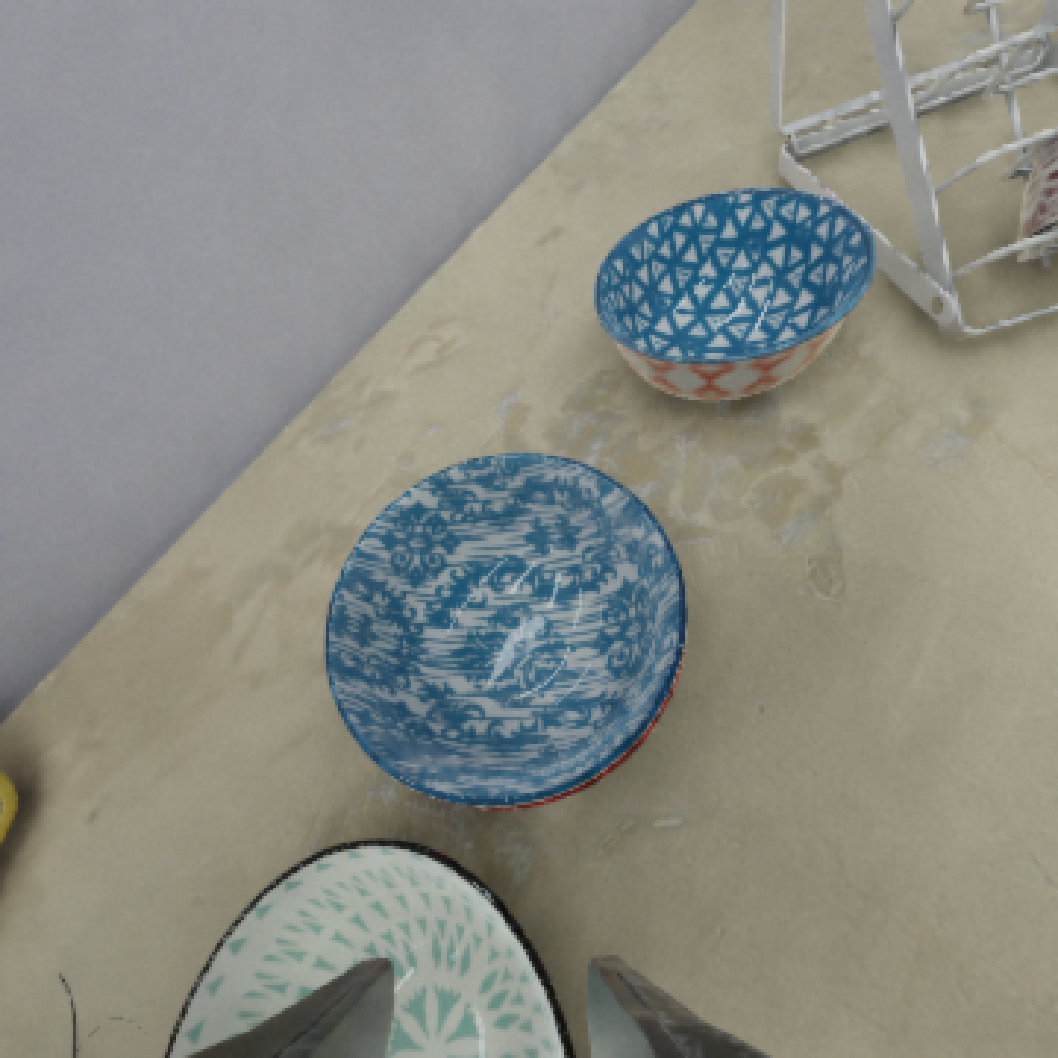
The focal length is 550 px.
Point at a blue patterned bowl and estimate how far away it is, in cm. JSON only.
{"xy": [527, 689], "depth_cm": 20.9}
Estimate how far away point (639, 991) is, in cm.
7.1
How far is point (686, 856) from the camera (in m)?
0.189
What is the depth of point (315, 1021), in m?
0.064
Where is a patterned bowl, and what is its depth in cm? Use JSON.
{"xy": [771, 280], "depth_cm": 28.2}
